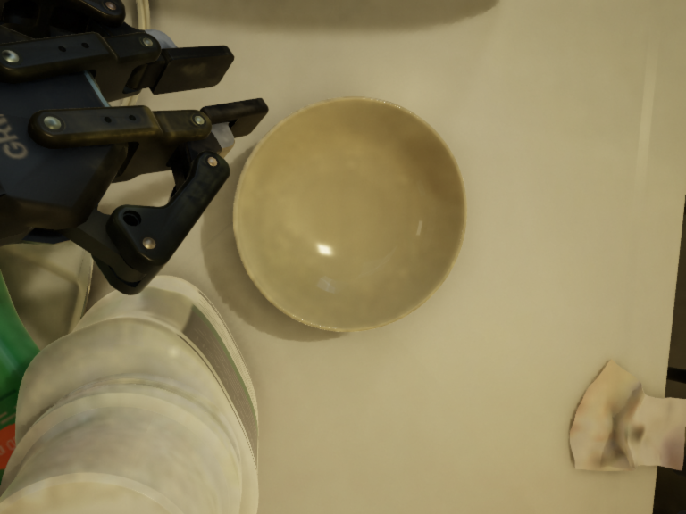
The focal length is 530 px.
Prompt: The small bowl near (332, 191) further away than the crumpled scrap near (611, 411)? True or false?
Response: False

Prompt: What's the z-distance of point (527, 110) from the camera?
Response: Its depth is about 38.5 cm.

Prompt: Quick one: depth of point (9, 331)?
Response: Close to 27.6 cm.

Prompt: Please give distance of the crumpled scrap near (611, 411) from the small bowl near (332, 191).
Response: ~27.7 cm

